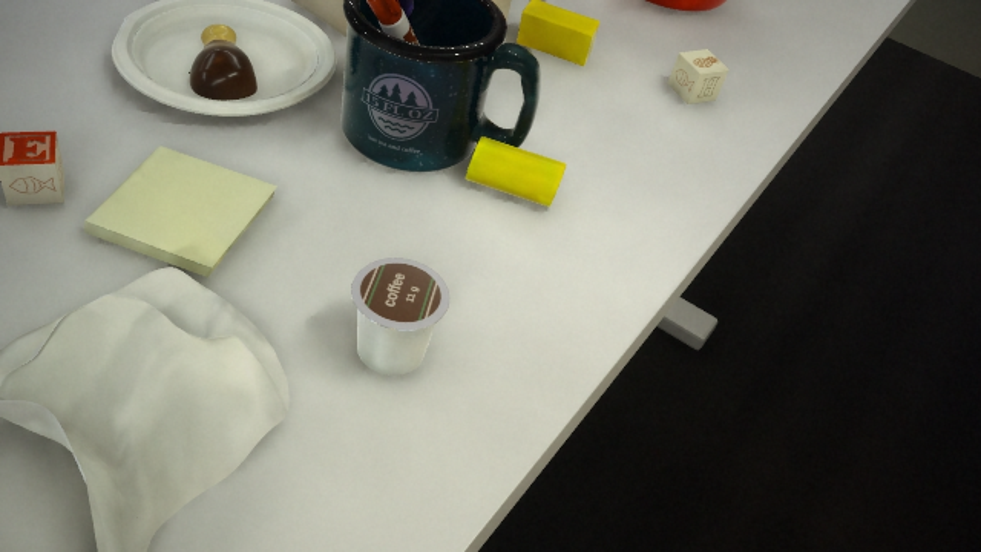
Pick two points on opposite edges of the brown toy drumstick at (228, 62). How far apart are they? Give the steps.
Real span: about 3.8 cm
Opposite edges: (193, 62), (250, 62)
Span in pixels = 250 - 193 = 57 px
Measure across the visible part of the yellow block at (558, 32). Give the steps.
Real span: about 6.1 cm
Opposite edges: (521, 19), (593, 44)
Span in pixels = sqrt((593 - 521)^2 + (44 - 19)^2) = 76 px
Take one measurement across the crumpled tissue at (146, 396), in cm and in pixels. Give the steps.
Real span: about 10.8 cm
Opposite edges: (70, 452), (249, 322)
Span in pixels = sqrt((249 - 70)^2 + (452 - 322)^2) = 221 px
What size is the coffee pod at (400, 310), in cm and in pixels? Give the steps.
Real span: about 6.2 cm
Opposite edges: (400, 257), (400, 375)
Span in pixels = 375 - 257 = 118 px
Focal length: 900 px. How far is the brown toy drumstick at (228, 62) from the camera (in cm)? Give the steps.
Depth = focal length * real span / span in pixels = 900 * 3.8 / 57 = 60.0 cm
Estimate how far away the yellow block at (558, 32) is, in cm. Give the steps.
Depth = focal length * real span / span in pixels = 900 * 6.1 / 76 = 72.2 cm
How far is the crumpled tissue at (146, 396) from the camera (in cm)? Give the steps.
Depth = focal length * real span / span in pixels = 900 * 10.8 / 221 = 44.0 cm
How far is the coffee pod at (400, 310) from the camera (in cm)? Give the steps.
Depth = focal length * real span / span in pixels = 900 * 6.2 / 118 = 47.3 cm
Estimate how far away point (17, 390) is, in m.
0.422
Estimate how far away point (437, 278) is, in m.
0.470
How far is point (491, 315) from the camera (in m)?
0.523
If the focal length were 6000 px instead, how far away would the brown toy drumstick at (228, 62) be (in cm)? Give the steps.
Depth = focal length * real span / span in pixels = 6000 * 3.8 / 57 = 400.0 cm
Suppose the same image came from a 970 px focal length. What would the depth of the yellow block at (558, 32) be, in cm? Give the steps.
Depth = focal length * real span / span in pixels = 970 * 6.1 / 76 = 77.9 cm
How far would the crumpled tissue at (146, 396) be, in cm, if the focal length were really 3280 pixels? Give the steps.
Depth = focal length * real span / span in pixels = 3280 * 10.8 / 221 = 160.3 cm
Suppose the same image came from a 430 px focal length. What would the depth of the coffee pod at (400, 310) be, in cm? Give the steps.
Depth = focal length * real span / span in pixels = 430 * 6.2 / 118 = 22.6 cm
